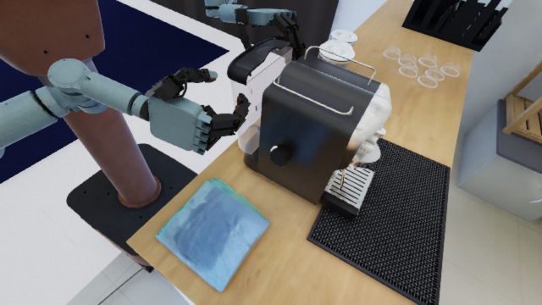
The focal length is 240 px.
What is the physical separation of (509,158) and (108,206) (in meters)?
2.196

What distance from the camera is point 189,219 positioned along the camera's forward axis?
22.71 inches

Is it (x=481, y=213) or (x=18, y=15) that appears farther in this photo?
(x=481, y=213)

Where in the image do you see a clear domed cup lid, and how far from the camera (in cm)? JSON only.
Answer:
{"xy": [427, 78], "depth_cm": 104.6}

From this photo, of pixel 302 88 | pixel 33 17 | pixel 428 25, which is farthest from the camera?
pixel 428 25

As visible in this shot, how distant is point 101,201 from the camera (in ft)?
3.781

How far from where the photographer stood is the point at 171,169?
4.277ft

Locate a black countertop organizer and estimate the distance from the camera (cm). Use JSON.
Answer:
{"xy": [453, 29], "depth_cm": 133.4}

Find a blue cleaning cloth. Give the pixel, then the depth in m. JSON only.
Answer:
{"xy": [221, 217], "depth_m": 0.587}

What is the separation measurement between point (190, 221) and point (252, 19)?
52.7 centimetres

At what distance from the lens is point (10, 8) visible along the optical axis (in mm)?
479

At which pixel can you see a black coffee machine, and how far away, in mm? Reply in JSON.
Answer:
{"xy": [308, 138], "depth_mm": 480}

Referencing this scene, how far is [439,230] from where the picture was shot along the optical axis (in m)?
0.617

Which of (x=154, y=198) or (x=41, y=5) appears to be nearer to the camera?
(x=41, y=5)

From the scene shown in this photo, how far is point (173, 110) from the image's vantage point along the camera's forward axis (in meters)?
0.422

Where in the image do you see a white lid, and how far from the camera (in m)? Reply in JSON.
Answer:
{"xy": [346, 35], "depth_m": 1.017}

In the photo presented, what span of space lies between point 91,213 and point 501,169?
2.290m

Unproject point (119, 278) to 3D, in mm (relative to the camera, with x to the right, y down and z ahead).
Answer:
(-745, 620, 1203)

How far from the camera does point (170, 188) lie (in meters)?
1.230

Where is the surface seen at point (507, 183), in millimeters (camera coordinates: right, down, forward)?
(1501, 196, 1548)

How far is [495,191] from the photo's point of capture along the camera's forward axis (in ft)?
5.314

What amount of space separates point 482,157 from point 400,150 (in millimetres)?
1291
